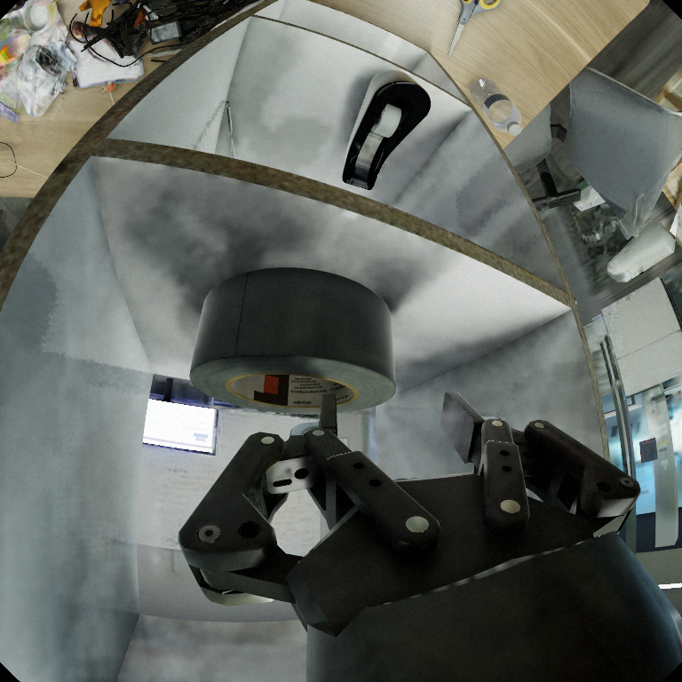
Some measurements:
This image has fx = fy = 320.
Q: distance between the scissors at [471, 10] and the tangled black cables at [174, 17]? Use a full sentence.
Answer: The estimated distance from the tangled black cables at [174, 17] to the scissors at [471, 10] is 55.9cm.
Q: distance between the clear plastic bottle at [490, 103] and the black tape dispenser at [406, 88]? Use a full sentence.
Answer: The estimated distance from the black tape dispenser at [406, 88] to the clear plastic bottle at [490, 103] is 34.2cm.
Q: distance between the spot at pixel [448, 24] and the spot at pixel [251, 587]? Use a full sentence.
Answer: The estimated distance from the spot at pixel [251, 587] to the spot at pixel [448, 24] is 77.8cm.
